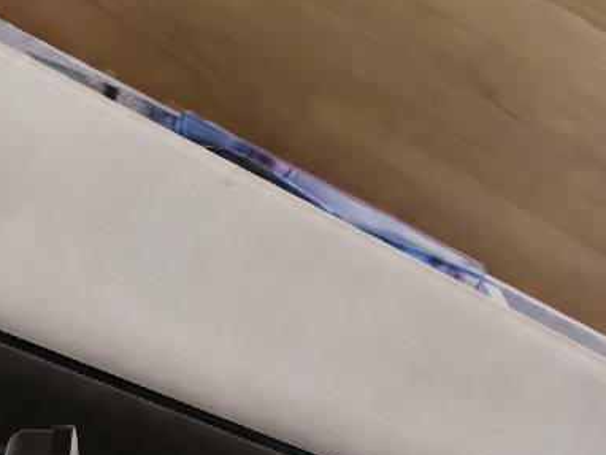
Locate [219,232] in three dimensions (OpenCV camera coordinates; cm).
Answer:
(-3.9, 0.2, 64.8)

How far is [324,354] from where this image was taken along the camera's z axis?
649 millimetres

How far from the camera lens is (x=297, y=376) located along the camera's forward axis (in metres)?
0.651

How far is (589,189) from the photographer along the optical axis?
1.255m

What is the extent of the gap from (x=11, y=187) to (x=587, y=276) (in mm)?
731

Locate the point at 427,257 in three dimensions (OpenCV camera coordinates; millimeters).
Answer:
(97, 24, 1080)

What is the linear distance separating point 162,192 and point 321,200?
0.442 metres

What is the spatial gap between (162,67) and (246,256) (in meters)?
0.656

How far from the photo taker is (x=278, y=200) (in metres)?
0.645

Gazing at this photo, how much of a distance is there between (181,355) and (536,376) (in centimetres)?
16.7

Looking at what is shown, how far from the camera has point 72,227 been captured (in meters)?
0.652

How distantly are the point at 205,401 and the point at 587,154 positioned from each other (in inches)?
27.01

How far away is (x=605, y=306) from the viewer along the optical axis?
126.3 cm

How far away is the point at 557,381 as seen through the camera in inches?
25.31

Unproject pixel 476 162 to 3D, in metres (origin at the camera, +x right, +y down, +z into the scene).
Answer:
(0.158, -0.059, 1.260)

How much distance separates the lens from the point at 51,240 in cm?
65.4

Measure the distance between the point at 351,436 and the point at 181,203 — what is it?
0.137 meters

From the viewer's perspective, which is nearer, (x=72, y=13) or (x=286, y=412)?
(x=286, y=412)

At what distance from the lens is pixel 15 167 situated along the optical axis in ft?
2.138
